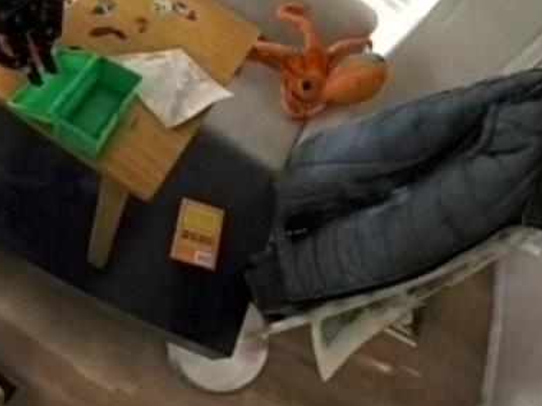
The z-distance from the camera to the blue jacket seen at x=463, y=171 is 0.623 meters.
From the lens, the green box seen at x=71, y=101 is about 0.539 meters away.
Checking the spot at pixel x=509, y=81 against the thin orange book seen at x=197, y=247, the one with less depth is the spot at pixel x=509, y=81.
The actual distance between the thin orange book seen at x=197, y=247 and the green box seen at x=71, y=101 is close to 0.701 meters.
